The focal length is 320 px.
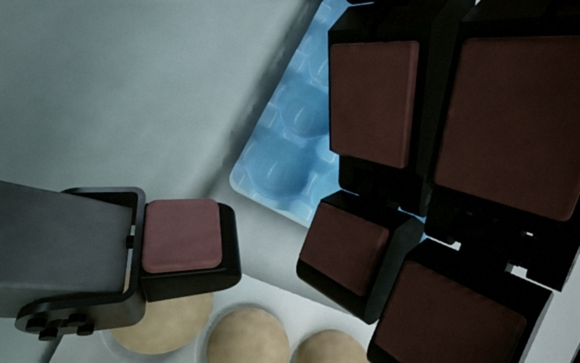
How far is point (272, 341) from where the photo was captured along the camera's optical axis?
0.16 metres

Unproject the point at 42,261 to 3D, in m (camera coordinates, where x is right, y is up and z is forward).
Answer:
(-0.058, -0.019, 0.075)

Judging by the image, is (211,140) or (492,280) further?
(211,140)

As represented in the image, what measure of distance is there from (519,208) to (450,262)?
0.065 feet

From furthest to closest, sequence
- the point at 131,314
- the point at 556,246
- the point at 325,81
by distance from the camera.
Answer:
the point at 325,81, the point at 131,314, the point at 556,246

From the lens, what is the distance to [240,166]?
0.626ft

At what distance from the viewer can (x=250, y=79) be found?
0.24 metres

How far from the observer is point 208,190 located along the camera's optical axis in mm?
215

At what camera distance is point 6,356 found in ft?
0.55

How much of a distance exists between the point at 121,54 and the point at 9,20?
0.07 meters

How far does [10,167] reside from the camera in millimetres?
186

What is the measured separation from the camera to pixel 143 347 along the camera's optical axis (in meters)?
0.13

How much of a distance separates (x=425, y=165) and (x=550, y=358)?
298 mm

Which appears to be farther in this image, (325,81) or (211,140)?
(325,81)

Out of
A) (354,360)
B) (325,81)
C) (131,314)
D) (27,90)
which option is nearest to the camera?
(131,314)

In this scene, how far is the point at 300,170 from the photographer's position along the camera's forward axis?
8.63 inches

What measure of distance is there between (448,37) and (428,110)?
16 millimetres

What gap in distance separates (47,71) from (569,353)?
0.45m

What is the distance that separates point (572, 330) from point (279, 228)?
0.28 meters

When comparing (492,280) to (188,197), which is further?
(188,197)

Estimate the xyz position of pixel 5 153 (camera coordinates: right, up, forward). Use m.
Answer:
(-0.167, 0.017, 0.187)

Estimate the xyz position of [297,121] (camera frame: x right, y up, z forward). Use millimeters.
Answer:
(5, 46, 241)

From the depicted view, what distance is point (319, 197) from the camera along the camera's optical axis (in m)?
0.23
